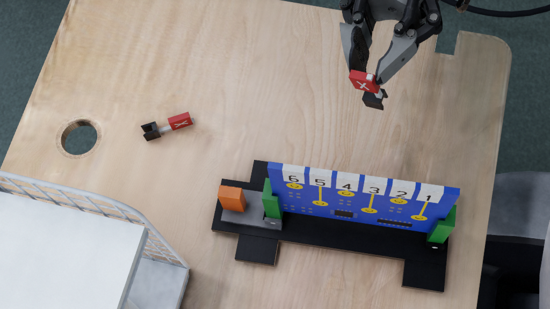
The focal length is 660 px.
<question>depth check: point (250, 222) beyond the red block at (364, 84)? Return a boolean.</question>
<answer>True</answer>
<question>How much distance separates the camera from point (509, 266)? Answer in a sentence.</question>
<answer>From the viewpoint of this photo, point (509, 266) is 1.169 metres away.</answer>
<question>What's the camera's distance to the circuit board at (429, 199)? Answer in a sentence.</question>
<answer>The picture puts the circuit board at (429, 199) at a depth of 0.633 metres.</answer>
